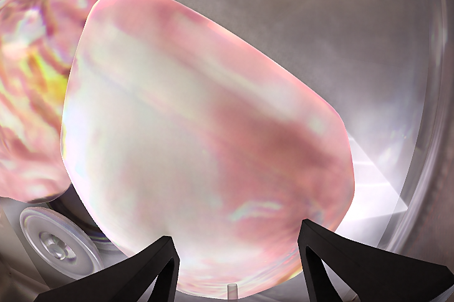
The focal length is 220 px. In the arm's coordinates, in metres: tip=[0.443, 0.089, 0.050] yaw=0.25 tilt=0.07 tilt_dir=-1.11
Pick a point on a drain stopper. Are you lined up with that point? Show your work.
Drain stopper: pixel (72, 260)
Going straight down, the gripper lands at: (237, 211)
Error right in the picture ≈ -0.140 m
Error up in the picture ≈ -0.061 m
Picture right, in the arm's axes = (cos(yaw), sin(yaw)) = (cos(0.25), sin(0.25)) = (0.969, 0.247)
Picture up, in the arm's axes = (-sin(yaw), cos(yaw)) = (-0.247, 0.969)
Move = error right × picture right + error up × picture up = -0.140 × (0.969, 0.247) + (-0.061) × (-0.247, 0.969) = (-0.121, -0.094) m
New position = tip + move = (0.443, 0.089) + (-0.121, -0.094) = (0.322, -0.005) m
Length of the move = √((-0.121)² + (-0.094)²) = 0.153 m
Lined up (within 0.02 m)? 0.153 ≥ 0.02, so no
